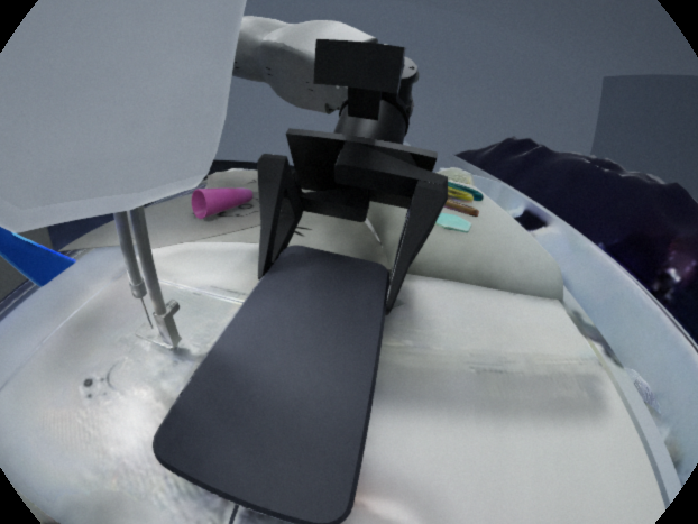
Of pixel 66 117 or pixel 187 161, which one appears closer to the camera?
pixel 66 117

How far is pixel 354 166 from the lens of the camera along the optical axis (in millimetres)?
160

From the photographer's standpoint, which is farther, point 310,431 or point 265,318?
point 265,318

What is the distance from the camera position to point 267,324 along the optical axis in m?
0.128

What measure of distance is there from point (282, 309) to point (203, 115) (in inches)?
3.85

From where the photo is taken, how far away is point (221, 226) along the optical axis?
0.293 m

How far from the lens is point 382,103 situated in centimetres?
19.1

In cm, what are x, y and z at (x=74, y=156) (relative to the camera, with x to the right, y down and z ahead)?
(-6.1, -2.3, 3.7)

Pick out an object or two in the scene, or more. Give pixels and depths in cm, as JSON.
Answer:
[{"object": "pink cone", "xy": [216, 200], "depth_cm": 29.9}, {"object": "black phone", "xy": [278, 349], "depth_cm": 11.7}]

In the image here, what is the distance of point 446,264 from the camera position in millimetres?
252

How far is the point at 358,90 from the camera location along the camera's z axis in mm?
144

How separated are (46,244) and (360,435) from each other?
0.658 meters

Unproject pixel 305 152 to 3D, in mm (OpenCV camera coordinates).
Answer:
(-31, -79, 187)

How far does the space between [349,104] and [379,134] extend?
33 millimetres

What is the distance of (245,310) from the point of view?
13.3 cm

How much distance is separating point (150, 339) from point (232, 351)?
70 millimetres

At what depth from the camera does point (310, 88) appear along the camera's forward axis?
25.1 centimetres

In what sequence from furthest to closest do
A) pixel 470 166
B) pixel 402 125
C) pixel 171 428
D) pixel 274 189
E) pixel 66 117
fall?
pixel 470 166
pixel 402 125
pixel 274 189
pixel 171 428
pixel 66 117
